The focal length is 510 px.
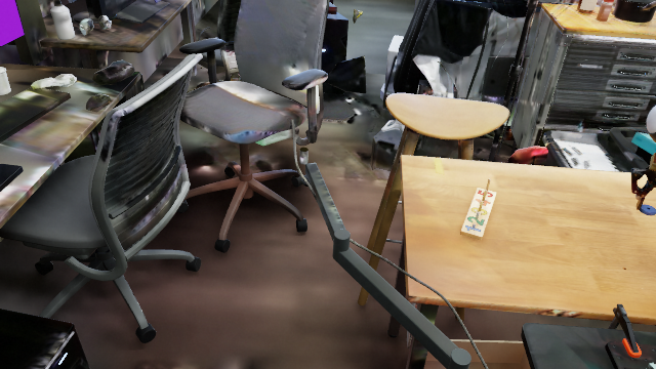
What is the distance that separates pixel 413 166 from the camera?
154.9 cm

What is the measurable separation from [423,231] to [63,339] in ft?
3.324

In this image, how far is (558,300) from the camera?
1.117m

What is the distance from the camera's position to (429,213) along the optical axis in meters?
1.358

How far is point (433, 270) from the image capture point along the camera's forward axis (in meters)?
1.181

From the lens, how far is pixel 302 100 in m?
2.417

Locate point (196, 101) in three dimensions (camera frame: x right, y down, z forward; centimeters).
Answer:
(-58.5, -36.7, 225.8)

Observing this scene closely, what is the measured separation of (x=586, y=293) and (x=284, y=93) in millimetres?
1710

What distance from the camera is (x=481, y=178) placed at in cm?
150.6

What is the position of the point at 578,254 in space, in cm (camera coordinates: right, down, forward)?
(61.4, 17.2, 124.5)

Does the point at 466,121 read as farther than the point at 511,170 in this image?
Yes

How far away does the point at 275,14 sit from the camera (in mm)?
2307

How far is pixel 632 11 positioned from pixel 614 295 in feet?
5.769

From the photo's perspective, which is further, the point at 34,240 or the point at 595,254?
the point at 34,240

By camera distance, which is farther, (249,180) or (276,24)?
(249,180)

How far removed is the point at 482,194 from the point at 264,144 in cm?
104.6

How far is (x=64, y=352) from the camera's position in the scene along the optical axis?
1384 mm
